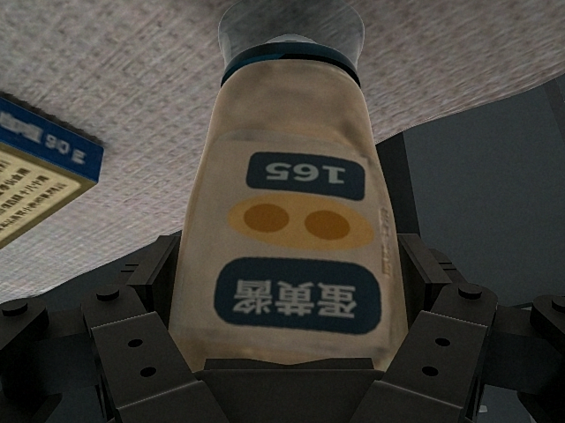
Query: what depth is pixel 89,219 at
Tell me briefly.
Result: It's 0.34 m away.
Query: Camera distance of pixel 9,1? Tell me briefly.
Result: Its depth is about 0.18 m.
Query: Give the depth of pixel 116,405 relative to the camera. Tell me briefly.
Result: About 0.07 m from the camera.
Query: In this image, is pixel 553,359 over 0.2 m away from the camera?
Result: No
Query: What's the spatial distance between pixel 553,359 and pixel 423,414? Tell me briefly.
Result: They're about 0.05 m apart.
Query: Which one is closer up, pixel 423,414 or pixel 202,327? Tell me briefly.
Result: Going with pixel 423,414.
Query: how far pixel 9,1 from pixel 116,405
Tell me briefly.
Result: Best guess: 0.18 m.
